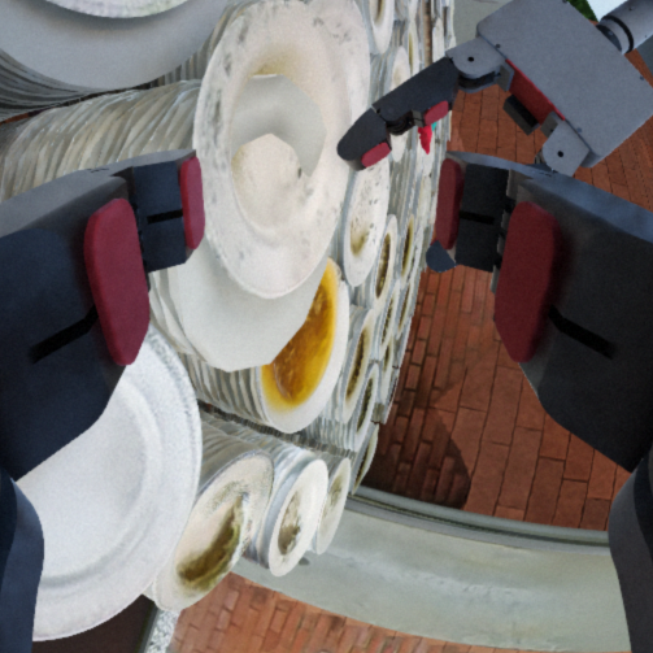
Along the camera's viewing axis, the point at (120,470) is 229 mm out.
From the viewpoint of this photo, the point at (184,482) is 268 mm away.
With the point at (565,396) set to zero depth, the point at (401,295) sits at 1171 mm.
In the real scene, the point at (565,396) and the point at (230,506) are separated by 476 mm, point to point.
